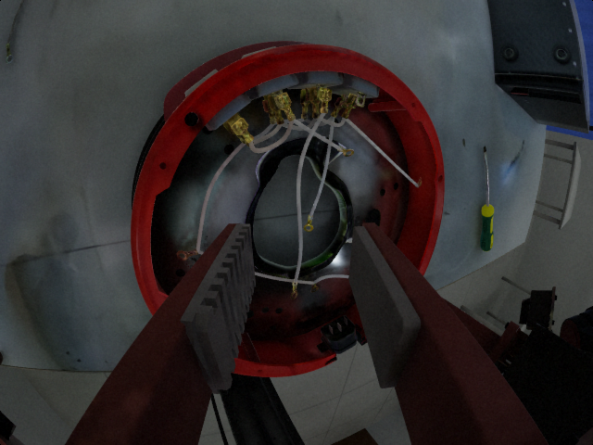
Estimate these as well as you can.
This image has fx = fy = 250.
**Question:** Is the short white wire at column 236, row 128 to the gripper's left or to its right?
**Answer:** left

**Question:** Operator question: how far should I jog the arm left/right and up/down to center on the short white wires at column 333, row 117 in centimetres? Just the number. Use signs: + is right and up.
**Answer:** 2.1, 4.4

**Question:** What's the end-effector-frame vertical offset between the gripper's line and the short white wire at column 236, row 128 in centimetres? Just the number. Use signs: + is up.
**Answer:** 3.7

